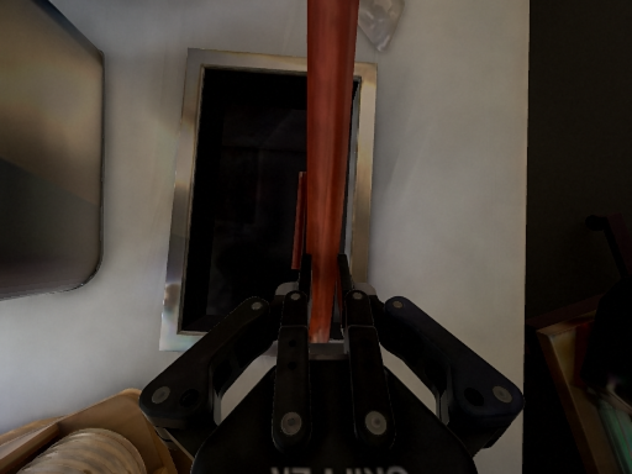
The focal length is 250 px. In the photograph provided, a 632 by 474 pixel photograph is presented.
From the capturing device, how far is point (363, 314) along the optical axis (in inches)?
4.59

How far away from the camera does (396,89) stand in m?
0.250

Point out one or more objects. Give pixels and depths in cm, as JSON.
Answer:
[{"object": "reddish-brown stick", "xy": [326, 80], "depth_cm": 11.4}]

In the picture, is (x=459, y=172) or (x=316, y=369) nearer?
(x=316, y=369)

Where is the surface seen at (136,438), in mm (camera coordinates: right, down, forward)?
(-137, 154, 195)

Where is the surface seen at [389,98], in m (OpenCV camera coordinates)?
(0.072, -0.136, 0.250)

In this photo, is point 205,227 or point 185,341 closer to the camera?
point 185,341

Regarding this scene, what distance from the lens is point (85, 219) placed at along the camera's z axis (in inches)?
8.53

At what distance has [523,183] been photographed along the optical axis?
0.248 meters

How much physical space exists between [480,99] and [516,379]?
0.270 meters

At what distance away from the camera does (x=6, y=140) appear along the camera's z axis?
0.158 metres

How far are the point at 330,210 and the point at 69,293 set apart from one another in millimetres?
255

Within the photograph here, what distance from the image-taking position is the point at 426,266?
0.241 meters

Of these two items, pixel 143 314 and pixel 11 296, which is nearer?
pixel 11 296

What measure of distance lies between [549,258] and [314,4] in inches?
59.74

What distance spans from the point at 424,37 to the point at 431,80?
45mm

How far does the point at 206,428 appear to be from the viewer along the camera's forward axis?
0.280ft

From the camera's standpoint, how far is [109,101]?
0.795 ft
